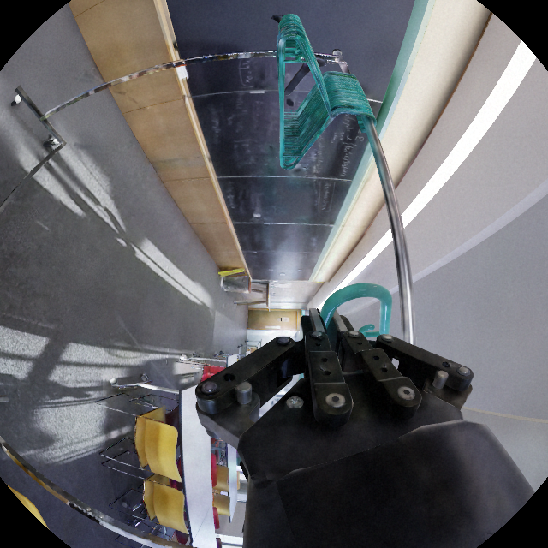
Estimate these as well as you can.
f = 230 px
range to the spot at pixel (387, 418)	6 cm
the metal clothes rack at (388, 190) z-depth	38 cm
the green hanger at (317, 136) range from camera	51 cm
foreground pick, the spot at pixel (221, 395) vs the spot at pixel (281, 490)	the spot at pixel (281, 490)
the spot at pixel (379, 354)/the spot at pixel (298, 413) closer to camera	the spot at pixel (298, 413)
depth to the spot at pixel (318, 341)	11 cm
